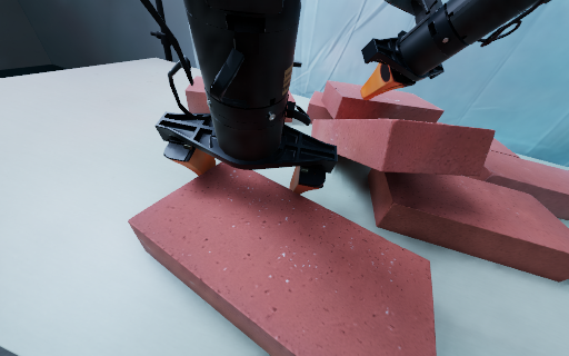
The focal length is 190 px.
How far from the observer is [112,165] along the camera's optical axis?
0.880 feet

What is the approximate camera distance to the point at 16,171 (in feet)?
0.77

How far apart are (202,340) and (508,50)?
2.746 ft

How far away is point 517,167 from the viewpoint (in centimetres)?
37.2

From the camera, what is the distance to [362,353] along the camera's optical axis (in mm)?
116

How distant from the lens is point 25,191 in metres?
0.22

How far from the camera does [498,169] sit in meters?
0.35

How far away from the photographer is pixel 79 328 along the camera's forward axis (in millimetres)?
140

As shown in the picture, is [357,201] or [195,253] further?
[357,201]

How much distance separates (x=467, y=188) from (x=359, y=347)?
29.2 cm

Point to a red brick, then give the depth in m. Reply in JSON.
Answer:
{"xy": [311, 288], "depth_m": 0.139}

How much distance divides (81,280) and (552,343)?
0.44 meters

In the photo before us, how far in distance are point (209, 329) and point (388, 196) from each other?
23.8cm

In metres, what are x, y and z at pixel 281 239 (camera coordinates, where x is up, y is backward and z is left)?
(-0.054, -0.165, 0.002)

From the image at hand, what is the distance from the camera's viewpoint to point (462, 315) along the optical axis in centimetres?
19.2

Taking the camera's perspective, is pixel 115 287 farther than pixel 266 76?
Yes

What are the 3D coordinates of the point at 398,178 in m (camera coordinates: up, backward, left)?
(-0.001, -0.273, -0.164)
